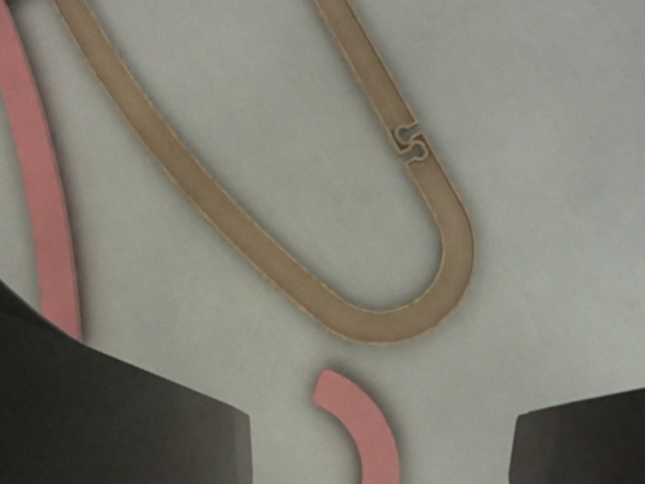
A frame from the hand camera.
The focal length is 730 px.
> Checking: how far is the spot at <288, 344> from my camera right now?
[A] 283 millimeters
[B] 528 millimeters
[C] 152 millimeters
[A] 283 millimeters
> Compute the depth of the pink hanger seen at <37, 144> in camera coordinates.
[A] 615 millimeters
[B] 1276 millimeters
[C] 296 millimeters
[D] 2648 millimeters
[C] 296 millimeters
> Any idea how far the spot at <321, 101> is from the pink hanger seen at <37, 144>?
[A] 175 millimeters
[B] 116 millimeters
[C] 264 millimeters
[B] 116 millimeters
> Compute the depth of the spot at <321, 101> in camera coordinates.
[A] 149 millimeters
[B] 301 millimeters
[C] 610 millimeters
[B] 301 millimeters
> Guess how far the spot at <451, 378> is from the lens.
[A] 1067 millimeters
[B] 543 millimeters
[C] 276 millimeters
[C] 276 millimeters
